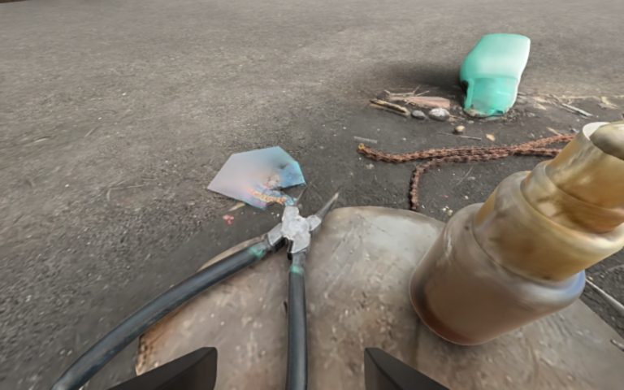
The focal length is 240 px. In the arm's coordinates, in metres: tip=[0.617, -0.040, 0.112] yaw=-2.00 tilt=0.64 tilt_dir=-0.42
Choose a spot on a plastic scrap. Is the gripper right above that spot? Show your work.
Plastic scrap: pixel (267, 175)
Spot straight below the gripper: (295, 379)
Offset right in the picture ≈ -0.042 m
Offset up in the picture ≈ 0.178 m
Picture right, in the arm's axes = (cos(yaw), sin(yaw)) = (cos(-2.00), sin(-2.00)) = (-0.416, -0.909)
Picture up, in the arm's axes = (-sin(yaw), cos(yaw)) = (0.909, -0.416)
Move = offset right × picture right + offset up × picture up = -0.042 × (-0.416, -0.909) + 0.178 × (0.909, -0.416) = (0.179, -0.036) m
New position = tip + move = (0.617, -0.040) + (0.179, -0.036) = (0.796, -0.076) m
Length of the move = √(0.179² + (-0.036)²) = 0.183 m
Lined up (within 0.02 m)? 0.183 ≥ 0.02, so no
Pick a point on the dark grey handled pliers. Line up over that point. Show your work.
Dark grey handled pliers: pixel (235, 262)
Spot straight below the gripper: (295, 379)
Offset right in the picture ≈ -0.034 m
Offset up in the picture ≈ 0.048 m
Picture right, in the arm's axes = (cos(yaw), sin(yaw)) = (cos(-2.00), sin(-2.00)) = (-0.416, -0.909)
Picture up, in the arm's axes = (-sin(yaw), cos(yaw)) = (0.909, -0.416)
Move = offset right × picture right + offset up × picture up = -0.034 × (-0.416, -0.909) + 0.048 × (0.909, -0.416) = (0.058, 0.011) m
New position = tip + move = (0.617, -0.040) + (0.058, 0.011) = (0.675, -0.029) m
Length of the move = √(0.058² + 0.011²) = 0.059 m
Lined up before the move (within 0.02 m)? 0.059 ≥ 0.02, so no
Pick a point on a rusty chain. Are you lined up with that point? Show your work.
Rusty chain: pixel (413, 197)
Spot straight below the gripper: (295, 379)
Offset right in the picture ≈ 0.117 m
Offset up in the picture ≈ 0.165 m
Picture right, in the arm's axes = (cos(yaw), sin(yaw)) = (cos(-2.00), sin(-2.00)) = (-0.416, -0.909)
Picture up, in the arm's axes = (-sin(yaw), cos(yaw)) = (0.909, -0.416)
Move = offset right × picture right + offset up × picture up = 0.117 × (-0.416, -0.909) + 0.165 × (0.909, -0.416) = (0.101, -0.175) m
New position = tip + move = (0.617, -0.040) + (0.101, -0.175) = (0.718, -0.215) m
Length of the move = √(0.101² + (-0.175)²) = 0.202 m
Lined up (within 0.02 m)? 0.202 ≥ 0.02, so no
